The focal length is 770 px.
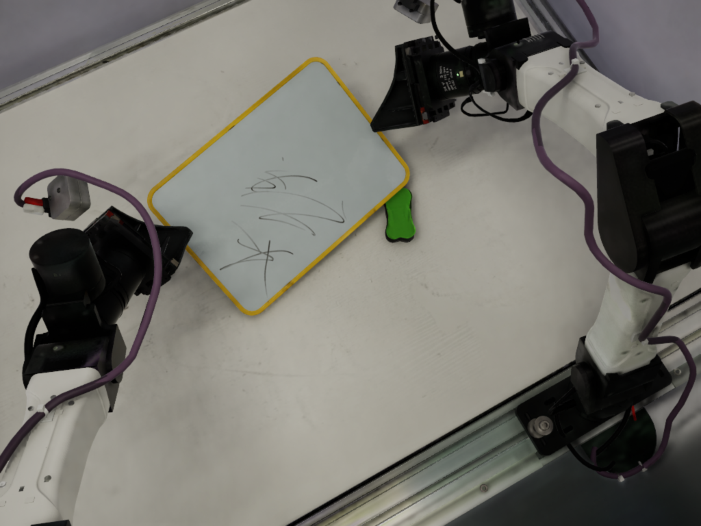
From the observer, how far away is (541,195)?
3.550 feet

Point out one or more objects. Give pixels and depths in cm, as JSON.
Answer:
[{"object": "green whiteboard eraser", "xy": [396, 231], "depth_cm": 104.7}]

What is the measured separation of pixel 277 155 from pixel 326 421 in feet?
1.152

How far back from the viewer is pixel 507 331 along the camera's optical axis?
1024 millimetres

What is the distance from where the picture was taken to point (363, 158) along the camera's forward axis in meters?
1.046

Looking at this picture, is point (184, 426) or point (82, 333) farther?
point (184, 426)

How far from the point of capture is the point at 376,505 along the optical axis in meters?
0.958

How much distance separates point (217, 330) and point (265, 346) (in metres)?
0.069

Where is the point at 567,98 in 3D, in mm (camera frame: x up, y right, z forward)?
(155, 203, 725)

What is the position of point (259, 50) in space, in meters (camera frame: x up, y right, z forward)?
(0.316, -0.136, 1.148)

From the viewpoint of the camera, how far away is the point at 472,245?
1.059m

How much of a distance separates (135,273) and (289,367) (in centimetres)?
26.5

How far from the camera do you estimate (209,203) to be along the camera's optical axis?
996 mm

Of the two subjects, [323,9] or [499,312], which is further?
[323,9]

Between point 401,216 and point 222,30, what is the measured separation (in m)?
0.401

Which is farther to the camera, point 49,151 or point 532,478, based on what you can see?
point 49,151

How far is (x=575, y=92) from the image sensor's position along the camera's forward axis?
71.7 centimetres

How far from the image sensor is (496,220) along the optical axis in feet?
3.512
